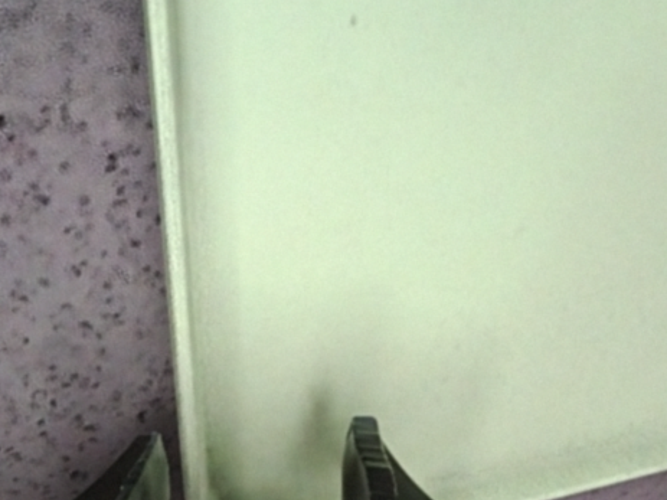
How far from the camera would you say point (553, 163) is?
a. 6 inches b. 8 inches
b. 8 inches

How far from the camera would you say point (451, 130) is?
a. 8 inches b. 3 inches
a. 8 inches

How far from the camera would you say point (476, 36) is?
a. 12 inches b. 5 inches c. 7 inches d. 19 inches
c. 7 inches

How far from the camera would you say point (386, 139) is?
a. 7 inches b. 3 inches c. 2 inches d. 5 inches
a. 7 inches

